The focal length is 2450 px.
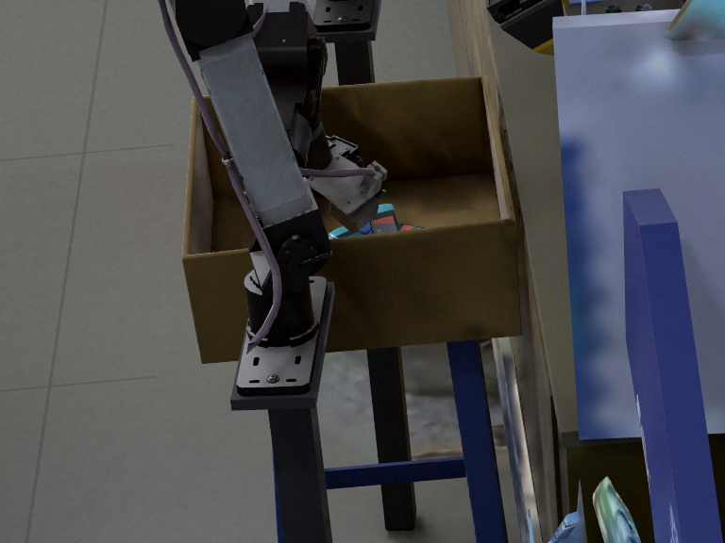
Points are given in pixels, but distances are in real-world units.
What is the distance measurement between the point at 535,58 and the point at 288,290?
2.262ft

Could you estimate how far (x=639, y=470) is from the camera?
223.3 centimetres

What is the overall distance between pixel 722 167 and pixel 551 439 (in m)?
0.399

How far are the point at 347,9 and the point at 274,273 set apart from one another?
82.9 cm

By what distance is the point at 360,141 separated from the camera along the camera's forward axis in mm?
2890

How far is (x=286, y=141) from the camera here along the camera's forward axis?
2.253 meters

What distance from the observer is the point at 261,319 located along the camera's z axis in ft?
7.666

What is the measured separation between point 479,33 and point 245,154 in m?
1.068

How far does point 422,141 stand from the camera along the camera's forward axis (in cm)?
289.1

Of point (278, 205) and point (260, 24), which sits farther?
point (260, 24)

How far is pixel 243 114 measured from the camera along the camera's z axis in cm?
222.5

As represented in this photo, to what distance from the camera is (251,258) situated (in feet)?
7.725

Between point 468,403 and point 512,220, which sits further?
point 468,403

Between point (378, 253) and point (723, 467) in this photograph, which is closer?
point (723, 467)

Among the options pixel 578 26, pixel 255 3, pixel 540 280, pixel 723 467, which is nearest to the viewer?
pixel 578 26

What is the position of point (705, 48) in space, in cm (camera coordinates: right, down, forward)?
(28.1, -18.3, 200.0)

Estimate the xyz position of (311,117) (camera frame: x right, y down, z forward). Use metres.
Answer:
(-0.054, -0.164, 2.601)

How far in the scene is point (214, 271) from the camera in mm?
2544

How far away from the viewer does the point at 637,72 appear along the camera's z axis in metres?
2.015

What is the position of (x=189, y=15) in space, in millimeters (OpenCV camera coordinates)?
(-152, -224, 2145)

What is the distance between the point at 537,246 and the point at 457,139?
41.8cm

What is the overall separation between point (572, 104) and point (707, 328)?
0.246 metres

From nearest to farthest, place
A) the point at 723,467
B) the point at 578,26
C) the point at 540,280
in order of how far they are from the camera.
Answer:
the point at 578,26 → the point at 723,467 → the point at 540,280
